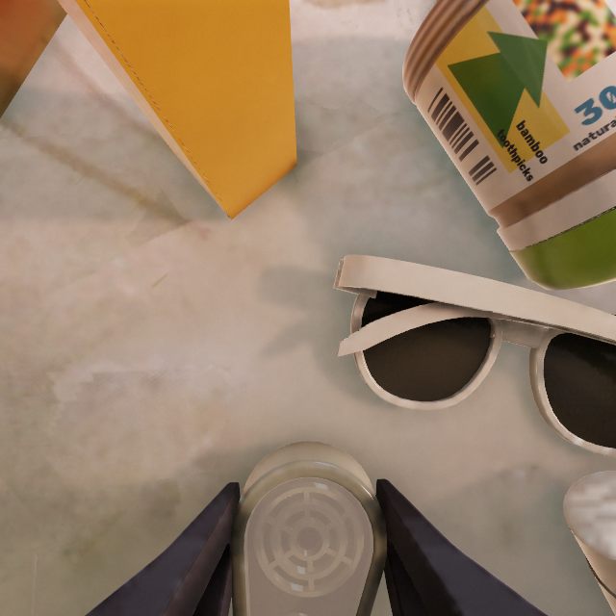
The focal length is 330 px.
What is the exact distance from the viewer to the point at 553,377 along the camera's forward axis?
0.339 ft

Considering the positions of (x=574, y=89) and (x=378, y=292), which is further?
(x=378, y=292)

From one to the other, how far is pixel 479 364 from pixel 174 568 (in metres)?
0.094

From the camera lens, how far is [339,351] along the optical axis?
90mm

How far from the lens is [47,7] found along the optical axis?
0.102 m

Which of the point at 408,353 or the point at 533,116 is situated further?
the point at 408,353

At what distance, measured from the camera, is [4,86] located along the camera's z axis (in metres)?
0.103

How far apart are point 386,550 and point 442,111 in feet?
0.378

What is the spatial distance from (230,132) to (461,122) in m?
0.057

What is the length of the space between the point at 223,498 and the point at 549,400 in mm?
101

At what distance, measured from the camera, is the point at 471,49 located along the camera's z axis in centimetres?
7.4

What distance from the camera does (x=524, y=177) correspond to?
0.252 ft

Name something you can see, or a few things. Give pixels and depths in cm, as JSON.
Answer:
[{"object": "white sunglasses", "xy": [423, 320], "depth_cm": 8.8}, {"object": "grey correction tape", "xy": [320, 517], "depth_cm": 8.6}]

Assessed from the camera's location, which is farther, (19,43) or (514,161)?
(19,43)

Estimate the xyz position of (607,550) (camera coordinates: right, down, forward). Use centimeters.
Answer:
(7.3, 5.9, 8.0)

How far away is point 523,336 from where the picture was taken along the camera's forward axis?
0.103 meters

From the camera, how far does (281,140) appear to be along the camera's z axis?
0.087m

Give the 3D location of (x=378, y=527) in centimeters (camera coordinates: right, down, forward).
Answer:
(1.8, 5.7, 8.6)
